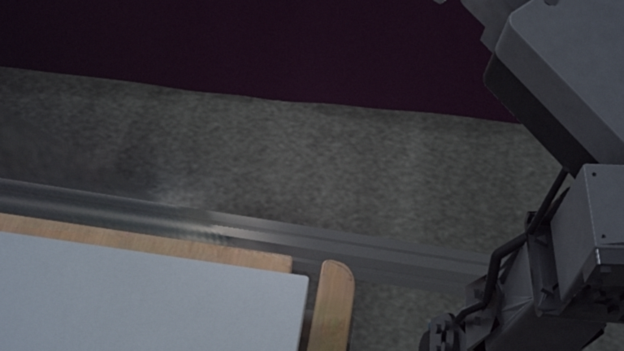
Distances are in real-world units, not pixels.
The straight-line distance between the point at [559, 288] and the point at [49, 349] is 0.74 metres.
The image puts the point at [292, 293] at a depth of 1.33 metres.
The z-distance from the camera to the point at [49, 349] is 1.27 metres.
